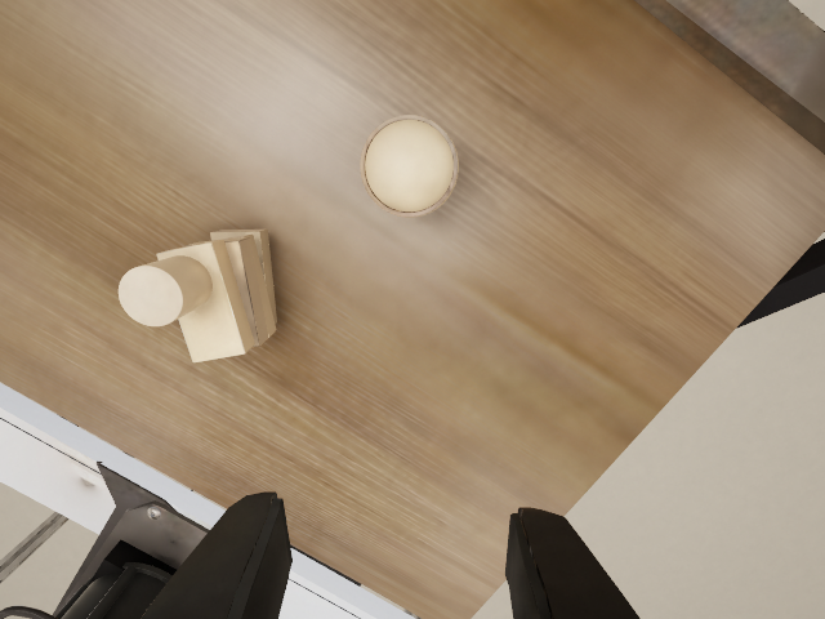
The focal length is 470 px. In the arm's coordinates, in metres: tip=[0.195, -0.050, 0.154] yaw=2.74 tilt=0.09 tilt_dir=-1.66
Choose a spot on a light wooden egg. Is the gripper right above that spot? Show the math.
Light wooden egg: pixel (422, 157)
Spot straight below the gripper: (415, 310)
Offset right in the picture ≈ 0.004 m
Offset up in the picture ≈ 0.090 m
Picture right, in the arm's axes = (cos(yaw), sin(yaw)) = (cos(2.74), sin(2.74)) = (-0.920, 0.391)
Picture up, in the arm's axes = (-sin(yaw), cos(yaw)) = (-0.391, -0.920)
Move = offset right * picture right + offset up * picture up = 0.004 * (-0.920, 0.391) + 0.090 * (-0.391, -0.920) = (-0.039, -0.081) m
New position = tip + move = (0.195, -0.050) + (-0.039, -0.081) = (0.156, -0.131) m
Distance to move = sqrt((-0.039)^2 + (-0.081)^2) = 0.090 m
Lined up (within 0.02 m)? 0.090 >= 0.02, so no
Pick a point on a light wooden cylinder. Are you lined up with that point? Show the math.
Light wooden cylinder: pixel (168, 302)
Spot straight below the gripper: (415, 310)
Offset right in the picture ≈ -0.108 m
Offset up in the picture ≈ 0.028 m
Picture right, in the arm's axes = (cos(yaw), sin(yaw)) = (cos(2.74), sin(2.74)) = (-0.920, 0.391)
Picture up, in the arm's axes = (-sin(yaw), cos(yaw)) = (-0.391, -0.920)
Move = offset right * picture right + offset up * picture up = -0.108 * (-0.920, 0.391) + 0.028 * (-0.391, -0.920) = (0.088, -0.068) m
New position = tip + move = (0.195, -0.050) + (0.088, -0.068) = (0.283, -0.118) m
Distance to move = sqrt(0.088^2 + (-0.068)^2) = 0.111 m
Lined up (within 0.02 m)? 0.111 >= 0.02, so no
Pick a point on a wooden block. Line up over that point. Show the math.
Wooden block: pixel (208, 337)
Spot straight below the gripper: (415, 310)
Offset right in the picture ≈ -0.108 m
Offset up in the picture ≈ 0.001 m
Picture right, in the arm's axes = (cos(yaw), sin(yaw)) = (cos(2.74), sin(2.74)) = (-0.920, 0.391)
Picture up, in the arm's axes = (-sin(yaw), cos(yaw)) = (-0.391, -0.920)
Move = offset right * picture right + offset up * picture up = -0.108 * (-0.920, 0.391) + 0.001 * (-0.391, -0.920) = (0.099, -0.043) m
New position = tip + move = (0.195, -0.050) + (0.099, -0.043) = (0.294, -0.093) m
Distance to move = sqrt(0.099^2 + (-0.043)^2) = 0.108 m
Already lined up (within 0.02 m)? 0.108 >= 0.02, so no
